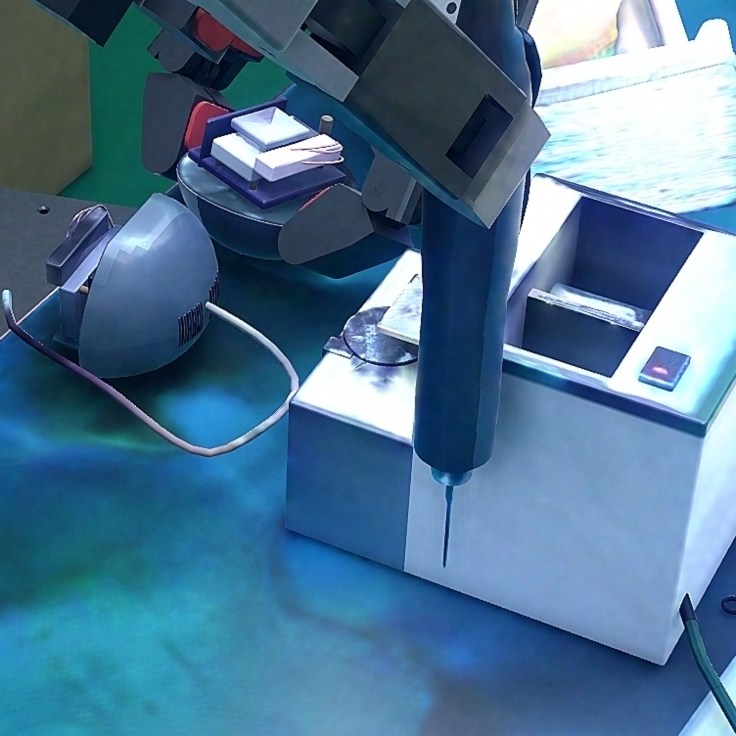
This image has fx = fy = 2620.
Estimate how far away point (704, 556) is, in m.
1.173
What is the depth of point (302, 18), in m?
0.716
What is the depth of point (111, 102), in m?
2.808
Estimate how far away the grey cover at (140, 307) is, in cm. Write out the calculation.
True size ~ 14.3 cm
Endpoints: (66, 237), (268, 429)
Size in the image = sqrt((268 - 66)**2 + (429 - 237)**2) = 279 px
Depth = focal length * true size / size in the image = 2620 * 14.3 / 279 = 134.3 cm
